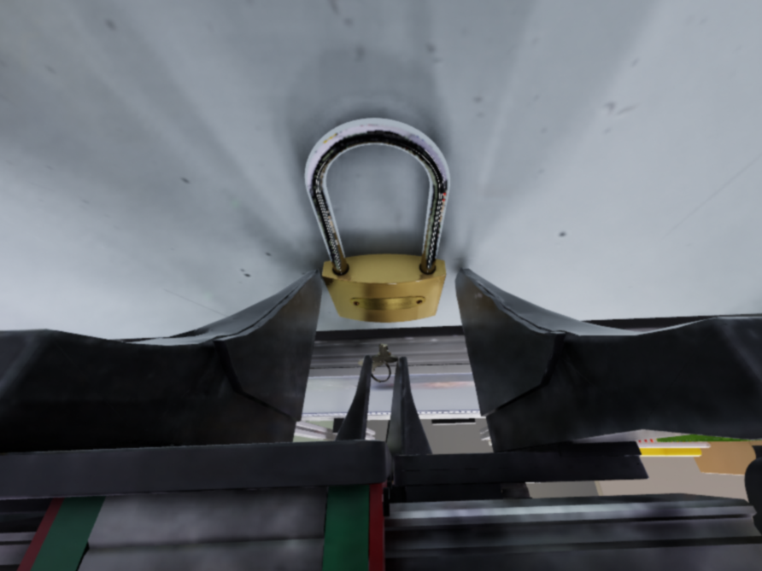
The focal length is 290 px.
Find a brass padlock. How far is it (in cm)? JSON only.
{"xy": [415, 293], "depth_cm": 13.8}
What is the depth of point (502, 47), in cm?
6.8
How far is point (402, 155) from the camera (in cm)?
9.3
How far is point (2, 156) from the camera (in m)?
0.092
